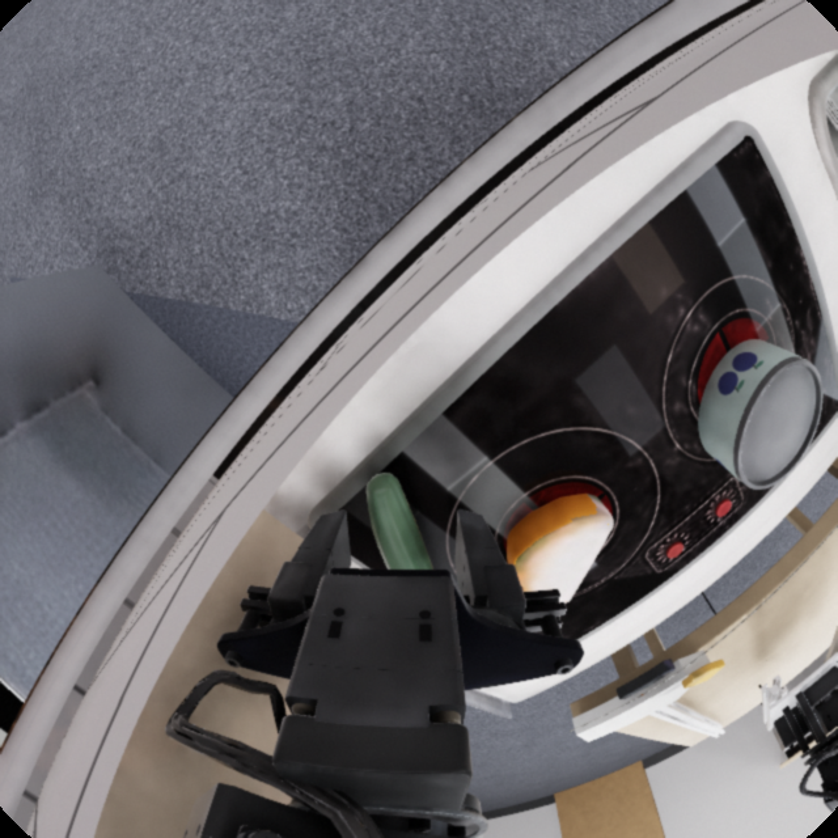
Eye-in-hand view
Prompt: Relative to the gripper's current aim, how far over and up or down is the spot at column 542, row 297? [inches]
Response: Right 2.0 inches / up 3.7 inches

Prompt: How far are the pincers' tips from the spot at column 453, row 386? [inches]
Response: 2.5 inches

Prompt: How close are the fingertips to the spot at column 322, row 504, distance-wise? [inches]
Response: 1.5 inches

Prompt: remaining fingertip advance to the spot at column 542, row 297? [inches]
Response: 0.3 inches

